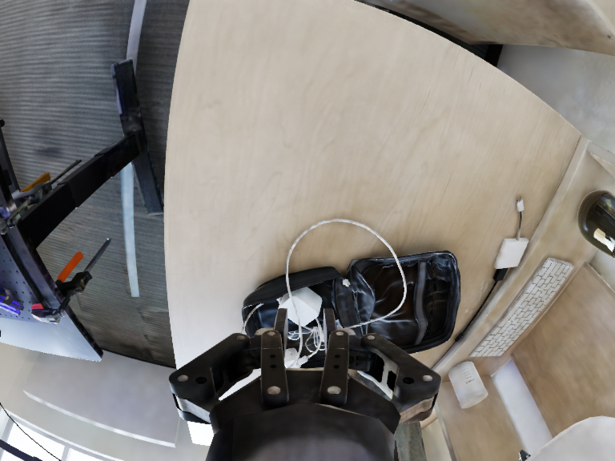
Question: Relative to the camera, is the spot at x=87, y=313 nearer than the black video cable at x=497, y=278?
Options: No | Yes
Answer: No

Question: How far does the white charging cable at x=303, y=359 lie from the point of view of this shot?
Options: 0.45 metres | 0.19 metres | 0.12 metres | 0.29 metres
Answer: 0.45 metres

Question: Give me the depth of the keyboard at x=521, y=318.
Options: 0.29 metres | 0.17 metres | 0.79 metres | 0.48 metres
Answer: 0.48 metres

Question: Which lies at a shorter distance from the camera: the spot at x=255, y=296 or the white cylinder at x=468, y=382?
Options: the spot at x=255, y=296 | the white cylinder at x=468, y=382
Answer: the spot at x=255, y=296

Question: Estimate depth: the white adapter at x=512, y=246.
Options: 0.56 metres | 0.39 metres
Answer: 0.39 metres

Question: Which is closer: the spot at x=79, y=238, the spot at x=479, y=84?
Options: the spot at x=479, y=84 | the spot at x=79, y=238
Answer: the spot at x=479, y=84

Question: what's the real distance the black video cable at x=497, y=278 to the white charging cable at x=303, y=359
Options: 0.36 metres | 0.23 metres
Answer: 0.36 metres

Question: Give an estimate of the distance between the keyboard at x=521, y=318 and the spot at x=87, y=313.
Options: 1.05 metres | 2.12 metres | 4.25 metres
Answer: 2.12 metres

